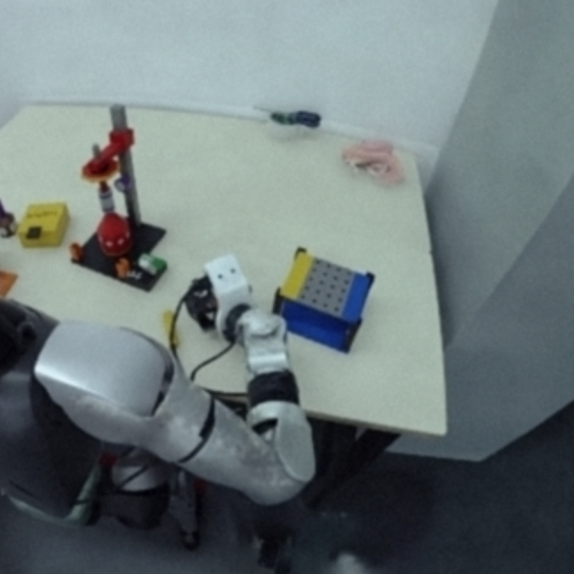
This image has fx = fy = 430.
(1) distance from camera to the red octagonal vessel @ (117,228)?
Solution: 69.6 centimeters
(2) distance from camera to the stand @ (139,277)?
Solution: 69.5 centimeters
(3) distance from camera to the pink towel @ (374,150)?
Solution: 100.4 centimeters
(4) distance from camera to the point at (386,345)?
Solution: 70.0 centimeters
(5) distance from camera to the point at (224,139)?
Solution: 104.3 centimeters
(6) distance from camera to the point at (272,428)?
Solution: 40.4 centimeters
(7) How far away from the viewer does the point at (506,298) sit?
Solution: 73.7 centimeters
